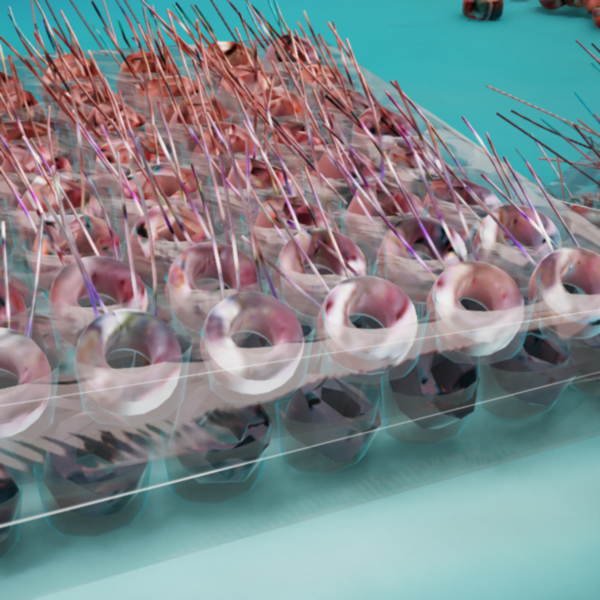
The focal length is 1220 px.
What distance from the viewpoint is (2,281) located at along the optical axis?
0.325 meters

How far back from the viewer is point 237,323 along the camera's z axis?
319 mm

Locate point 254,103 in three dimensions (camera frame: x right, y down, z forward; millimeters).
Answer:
(-16, -69, 426)

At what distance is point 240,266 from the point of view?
1.133ft

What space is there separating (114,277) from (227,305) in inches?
1.51

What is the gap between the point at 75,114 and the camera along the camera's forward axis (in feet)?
1.255

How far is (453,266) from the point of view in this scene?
1.120ft

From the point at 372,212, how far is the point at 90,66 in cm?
18.1

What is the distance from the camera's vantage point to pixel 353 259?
1.166 feet

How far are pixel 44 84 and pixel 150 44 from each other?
0.043m

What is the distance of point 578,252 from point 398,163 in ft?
0.300

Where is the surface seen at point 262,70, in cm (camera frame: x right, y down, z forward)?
(-1.5, -9.3, 49.5)

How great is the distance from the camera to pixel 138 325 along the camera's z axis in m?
0.308

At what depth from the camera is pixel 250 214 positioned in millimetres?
331

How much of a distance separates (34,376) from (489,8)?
22.40 inches

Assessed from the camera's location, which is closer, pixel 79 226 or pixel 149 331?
pixel 149 331

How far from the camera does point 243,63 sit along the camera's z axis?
0.532 metres

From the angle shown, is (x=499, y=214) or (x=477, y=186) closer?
(x=499, y=214)

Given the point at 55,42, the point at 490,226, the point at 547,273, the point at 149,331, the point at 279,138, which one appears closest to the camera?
the point at 149,331

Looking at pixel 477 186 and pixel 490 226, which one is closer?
pixel 490 226

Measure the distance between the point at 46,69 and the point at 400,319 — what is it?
243 millimetres

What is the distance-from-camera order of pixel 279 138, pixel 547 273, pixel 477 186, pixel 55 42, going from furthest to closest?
pixel 55 42, pixel 279 138, pixel 477 186, pixel 547 273

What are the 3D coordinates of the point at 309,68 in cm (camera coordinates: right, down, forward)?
(0.4, -9.8, 51.5)
